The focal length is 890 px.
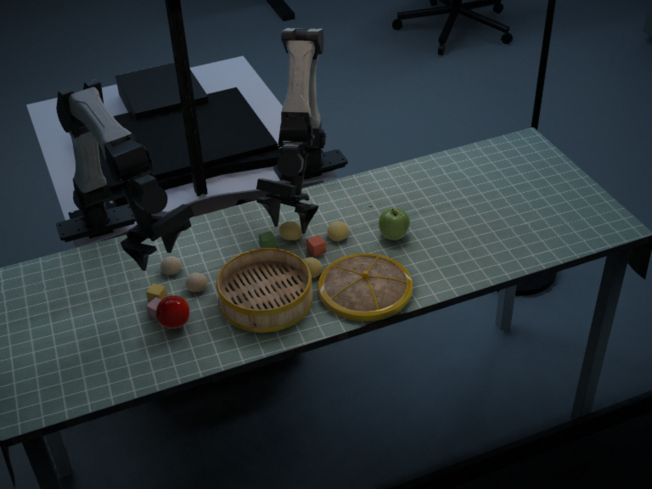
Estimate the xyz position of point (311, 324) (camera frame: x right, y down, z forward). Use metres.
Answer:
(-0.034, 0.181, 2.003)

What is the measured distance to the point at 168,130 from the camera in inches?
103.15

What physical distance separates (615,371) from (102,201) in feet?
5.574

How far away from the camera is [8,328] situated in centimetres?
202.2

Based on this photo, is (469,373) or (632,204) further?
(632,204)

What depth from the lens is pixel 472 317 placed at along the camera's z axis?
3.072 m

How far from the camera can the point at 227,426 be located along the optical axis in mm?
2735

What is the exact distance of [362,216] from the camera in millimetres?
2306

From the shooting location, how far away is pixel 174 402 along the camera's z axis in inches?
110.82

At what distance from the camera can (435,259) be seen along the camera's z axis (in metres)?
2.164

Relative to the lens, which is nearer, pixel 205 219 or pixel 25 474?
pixel 205 219

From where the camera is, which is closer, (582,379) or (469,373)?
(582,379)

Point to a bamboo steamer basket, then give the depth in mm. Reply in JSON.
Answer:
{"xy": [291, 267], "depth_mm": 2128}

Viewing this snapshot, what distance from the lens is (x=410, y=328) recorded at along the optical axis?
3.040m

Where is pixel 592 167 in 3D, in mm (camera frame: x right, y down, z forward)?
(1120, -323, 3739)

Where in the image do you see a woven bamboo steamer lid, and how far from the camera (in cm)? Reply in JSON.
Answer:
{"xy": [362, 284], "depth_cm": 204.7}

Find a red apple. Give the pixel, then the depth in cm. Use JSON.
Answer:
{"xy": [170, 314], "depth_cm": 195.3}

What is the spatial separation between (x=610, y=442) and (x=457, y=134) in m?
1.729

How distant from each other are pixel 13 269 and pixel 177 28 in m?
0.713

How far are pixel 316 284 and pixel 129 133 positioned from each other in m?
0.566

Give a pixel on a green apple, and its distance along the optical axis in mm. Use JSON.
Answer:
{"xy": [394, 222], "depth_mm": 2176}
